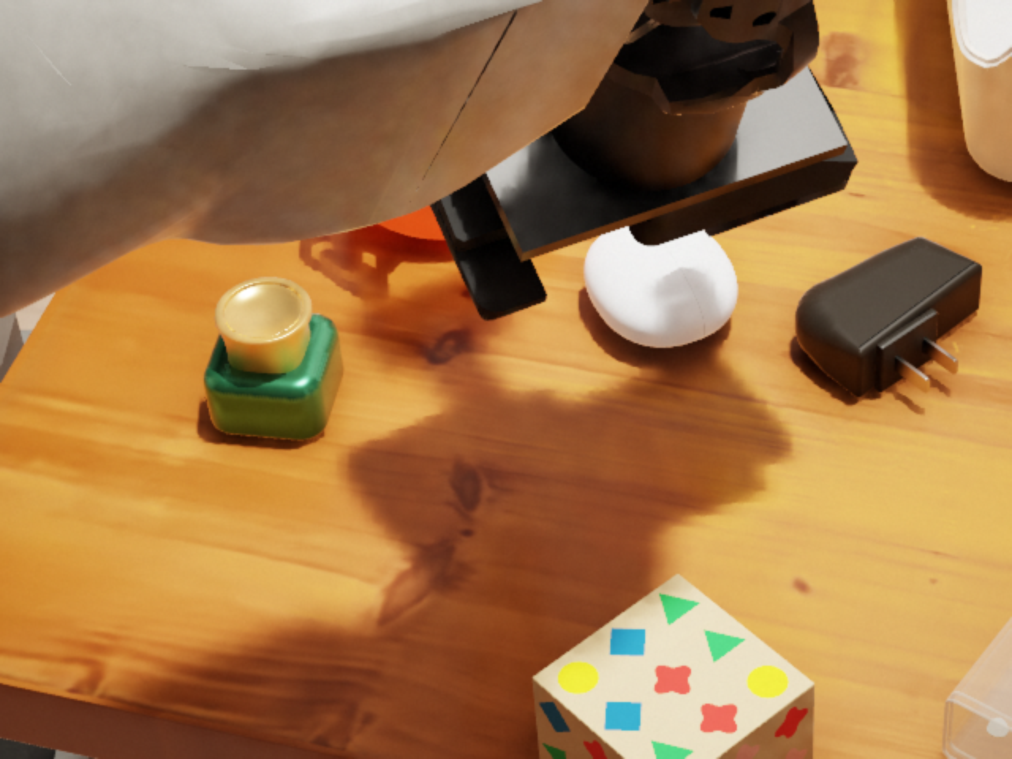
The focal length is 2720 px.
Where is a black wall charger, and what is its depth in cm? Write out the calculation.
Pixel: (897, 291)
Edges: (817, 364), (981, 284)
Size in the image = sqrt((981 - 817)^2 + (364 - 284)^2) = 182 px
Real size: about 6.3 cm
Depth = focal length * real size / size in the image = 2720 * 6.3 / 182 = 94.2 cm
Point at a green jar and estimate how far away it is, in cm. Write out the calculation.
Pixel: (250, 361)
Edges: (263, 436), (290, 280)
Size in the image = sqrt((290 - 263)^2 + (436 - 280)^2) = 158 px
Real size: about 5.2 cm
Depth = focal length * real size / size in the image = 2720 * 5.2 / 158 = 89.5 cm
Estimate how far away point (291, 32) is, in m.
0.559
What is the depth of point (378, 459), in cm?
88.5
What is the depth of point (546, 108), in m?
0.648
